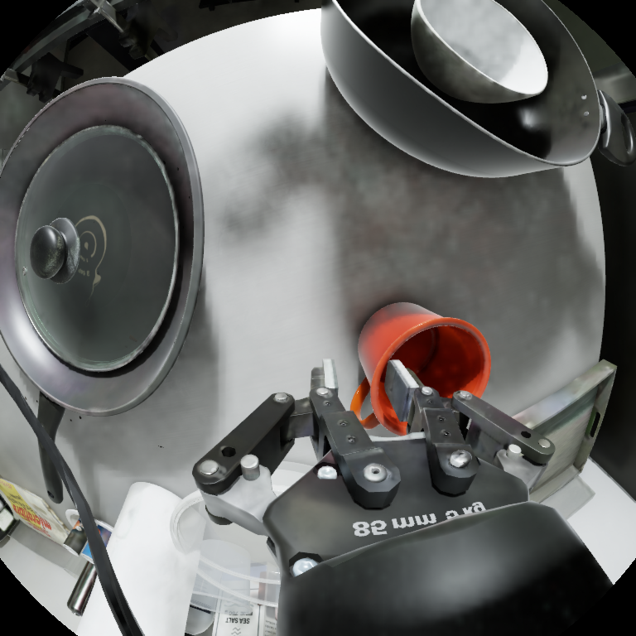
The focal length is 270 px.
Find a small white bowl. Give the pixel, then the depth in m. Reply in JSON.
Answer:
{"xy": [483, 56], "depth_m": 0.152}

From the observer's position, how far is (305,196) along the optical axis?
0.208 metres

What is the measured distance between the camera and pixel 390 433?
0.893 ft

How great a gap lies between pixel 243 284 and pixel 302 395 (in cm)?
11.6

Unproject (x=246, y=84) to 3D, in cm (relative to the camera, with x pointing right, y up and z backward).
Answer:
(-6.4, 20.8, -17.6)

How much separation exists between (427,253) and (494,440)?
0.572 ft

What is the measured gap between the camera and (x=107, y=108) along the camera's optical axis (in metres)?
0.148

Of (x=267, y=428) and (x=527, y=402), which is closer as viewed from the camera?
(x=267, y=428)

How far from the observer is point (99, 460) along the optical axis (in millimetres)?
273

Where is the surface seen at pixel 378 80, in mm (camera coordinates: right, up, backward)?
(35, 136, -114)

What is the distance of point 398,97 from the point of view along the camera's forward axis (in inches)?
4.59

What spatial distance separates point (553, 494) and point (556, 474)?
0.043 m

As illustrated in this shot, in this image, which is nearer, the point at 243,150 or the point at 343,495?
the point at 343,495

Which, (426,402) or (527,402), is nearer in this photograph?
(426,402)

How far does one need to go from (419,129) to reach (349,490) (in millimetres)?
189

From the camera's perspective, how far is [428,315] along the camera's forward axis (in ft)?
0.599

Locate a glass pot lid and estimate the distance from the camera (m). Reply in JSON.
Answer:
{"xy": [99, 272], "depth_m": 0.175}

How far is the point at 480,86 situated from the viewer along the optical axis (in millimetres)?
128

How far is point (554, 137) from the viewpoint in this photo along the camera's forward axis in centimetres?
15.1
